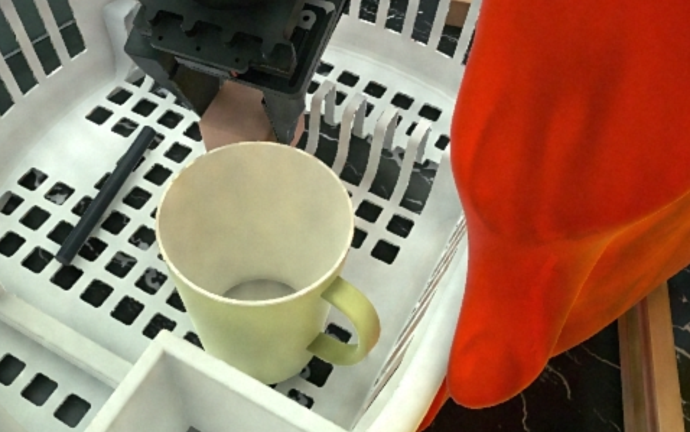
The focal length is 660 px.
(1) How far back from the lens is the white plastic basket near <139, 424>?
Options: 98.3 cm | 50.8 cm | 26.3 cm | 190.0 cm
Solution: 26.3 cm
(2) How far back from the lens is the point at <645, 184>?
Options: 61.7 cm | 132.2 cm | 13.4 cm | 28.8 cm
Solution: 13.4 cm
(3) How far back from the lens is the light green mug near <260, 294>?
Options: 55.5 cm | 25.5 cm | 17.3 cm | 37.6 cm
Solution: 37.6 cm
(4) How far back from the lens is the black pen near <117, 181>?
Options: 80.2 cm | 40.8 cm
Solution: 40.8 cm
